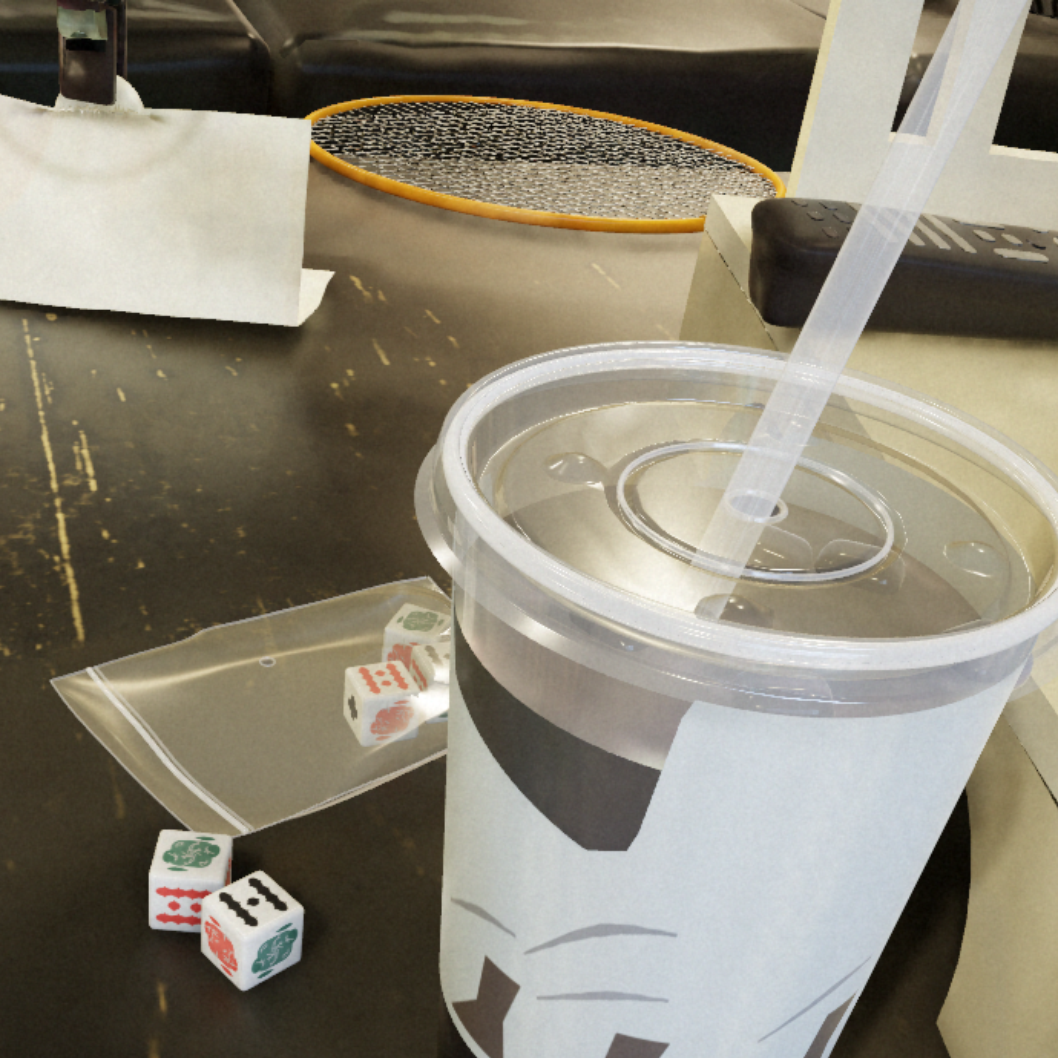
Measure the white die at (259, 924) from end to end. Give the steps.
Real size ~ 2.4 cm
Edge pixels: (205, 955), (298, 903)
Apparent size = sqrt((298 - 205)**2 + (955 - 903)**2) = 107 px
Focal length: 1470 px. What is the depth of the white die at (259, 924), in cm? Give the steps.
Depth = focal length * real size / apparent size = 1470 * 2.4 / 107 = 33.0 cm
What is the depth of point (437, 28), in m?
1.242
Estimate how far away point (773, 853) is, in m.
0.183
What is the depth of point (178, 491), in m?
0.493
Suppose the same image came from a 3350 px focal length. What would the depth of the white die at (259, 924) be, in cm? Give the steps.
Depth = focal length * real size / apparent size = 3350 * 2.4 / 107 = 75.1 cm
